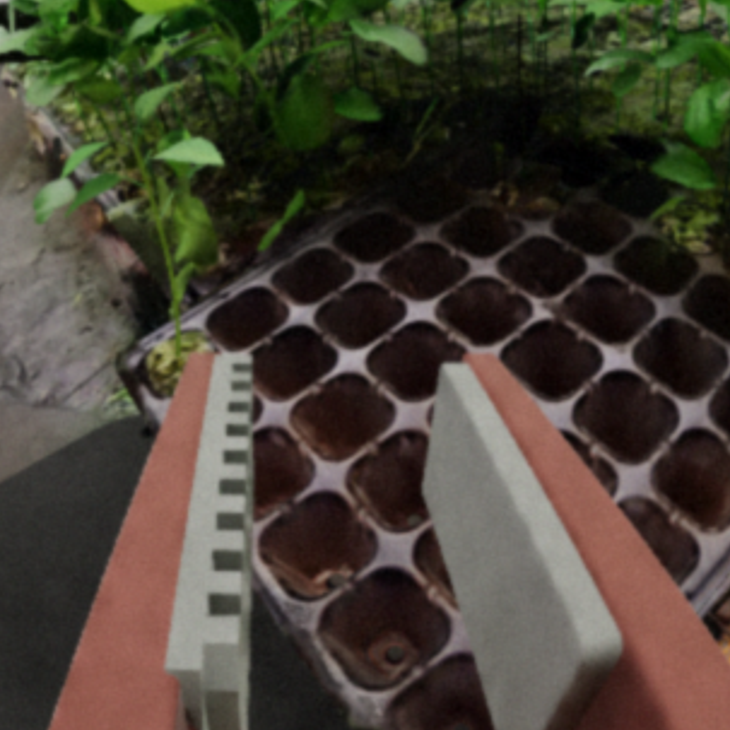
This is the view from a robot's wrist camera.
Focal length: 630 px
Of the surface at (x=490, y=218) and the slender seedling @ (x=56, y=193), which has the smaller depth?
The slender seedling @ (x=56, y=193)
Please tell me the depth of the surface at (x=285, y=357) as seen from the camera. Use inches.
12.5 in
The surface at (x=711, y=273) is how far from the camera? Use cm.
28.7 cm
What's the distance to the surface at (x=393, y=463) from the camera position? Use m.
0.267 m
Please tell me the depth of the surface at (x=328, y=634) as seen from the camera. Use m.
0.211 m
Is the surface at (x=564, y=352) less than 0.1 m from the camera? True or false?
False
